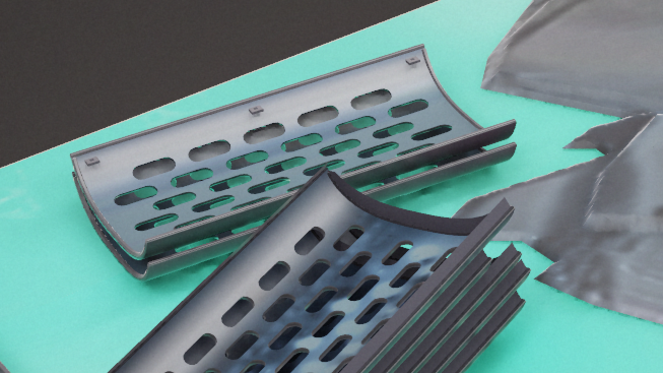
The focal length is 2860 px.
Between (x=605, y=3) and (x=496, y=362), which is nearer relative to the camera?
(x=496, y=362)

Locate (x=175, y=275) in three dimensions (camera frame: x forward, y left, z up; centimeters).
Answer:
(126.1, 6.9, -3.9)

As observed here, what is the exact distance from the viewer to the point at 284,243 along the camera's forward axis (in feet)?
3.831

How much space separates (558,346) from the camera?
1194 millimetres

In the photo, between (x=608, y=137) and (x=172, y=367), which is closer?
(x=172, y=367)

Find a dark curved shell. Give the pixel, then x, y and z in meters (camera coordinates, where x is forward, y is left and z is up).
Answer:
(411, 68), at (1.351, -0.038, 0.056)

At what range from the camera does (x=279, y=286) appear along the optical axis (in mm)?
1153

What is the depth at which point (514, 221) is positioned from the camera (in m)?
1.271

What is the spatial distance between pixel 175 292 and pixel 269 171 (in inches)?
3.83

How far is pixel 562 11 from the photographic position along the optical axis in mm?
1424

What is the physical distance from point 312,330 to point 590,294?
0.485 feet

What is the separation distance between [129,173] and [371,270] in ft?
0.586

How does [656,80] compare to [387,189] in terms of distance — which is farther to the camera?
[656,80]

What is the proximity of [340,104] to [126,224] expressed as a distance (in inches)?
4.96

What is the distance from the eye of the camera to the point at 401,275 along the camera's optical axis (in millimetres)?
1177

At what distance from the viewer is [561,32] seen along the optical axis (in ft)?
4.615

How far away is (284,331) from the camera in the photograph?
1.165 m

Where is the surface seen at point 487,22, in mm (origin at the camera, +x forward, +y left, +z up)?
(1434, -79, 82)

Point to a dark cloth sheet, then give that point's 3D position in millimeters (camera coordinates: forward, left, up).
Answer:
(621, 224), at (1258, -128, -17)
